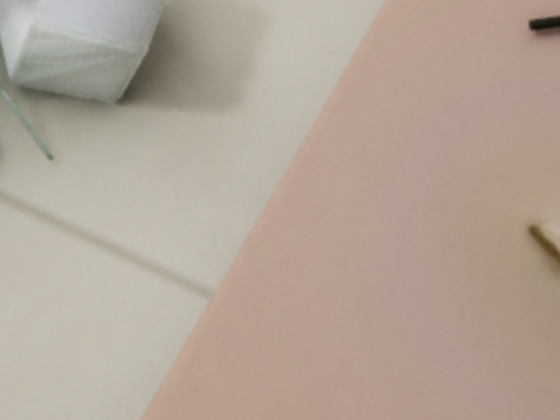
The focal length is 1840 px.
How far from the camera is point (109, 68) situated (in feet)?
3.032

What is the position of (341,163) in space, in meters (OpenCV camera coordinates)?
(0.031, -0.023, 0.915)

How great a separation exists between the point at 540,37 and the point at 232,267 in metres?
0.207

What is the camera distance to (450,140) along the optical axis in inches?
36.34

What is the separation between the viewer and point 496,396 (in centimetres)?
85.8

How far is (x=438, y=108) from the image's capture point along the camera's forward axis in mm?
932

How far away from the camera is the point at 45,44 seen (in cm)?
92.0

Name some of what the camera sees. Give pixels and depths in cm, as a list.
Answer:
- black cable (557, 21): 95.0 cm

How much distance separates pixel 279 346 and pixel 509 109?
6.94 inches

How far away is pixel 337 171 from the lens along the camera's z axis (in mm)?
913

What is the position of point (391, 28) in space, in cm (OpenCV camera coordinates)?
(5.8, -9.4, 95.4)

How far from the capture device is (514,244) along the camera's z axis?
89.6 cm

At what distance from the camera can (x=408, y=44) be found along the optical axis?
950mm
